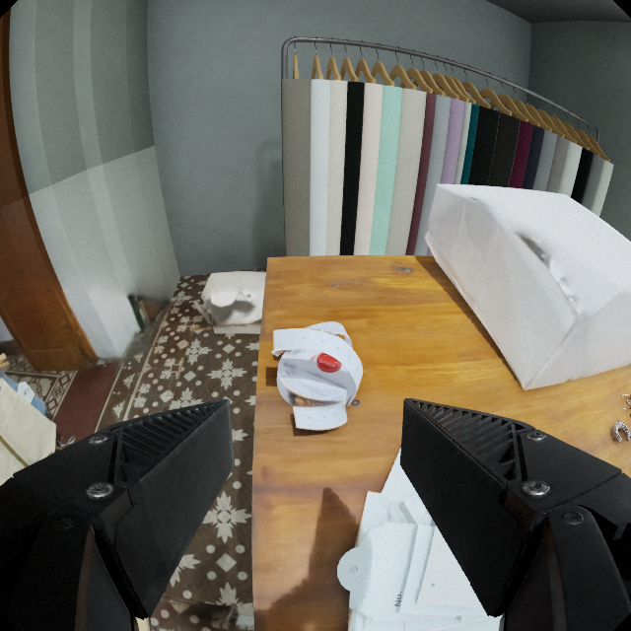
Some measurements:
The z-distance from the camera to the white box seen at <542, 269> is 22.2 centimetres.
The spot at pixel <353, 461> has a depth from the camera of 19.9 centimetres.
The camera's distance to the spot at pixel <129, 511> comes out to 3.5 centimetres.
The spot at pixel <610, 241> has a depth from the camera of 25.0 centimetres.
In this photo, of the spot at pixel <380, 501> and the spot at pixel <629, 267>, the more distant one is the spot at pixel <629, 267>.
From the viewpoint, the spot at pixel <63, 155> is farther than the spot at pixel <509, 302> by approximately 65.9 centimetres.
